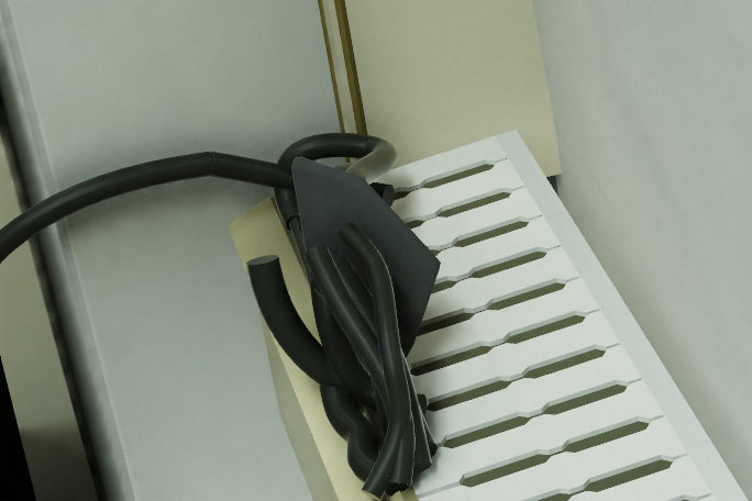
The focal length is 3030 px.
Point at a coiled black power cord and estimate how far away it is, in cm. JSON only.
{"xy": [384, 265], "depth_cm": 52.3}
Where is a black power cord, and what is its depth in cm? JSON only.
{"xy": [214, 164], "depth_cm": 59.2}
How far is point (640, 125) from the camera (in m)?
0.53
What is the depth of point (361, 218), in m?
0.53
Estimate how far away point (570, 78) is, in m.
0.59
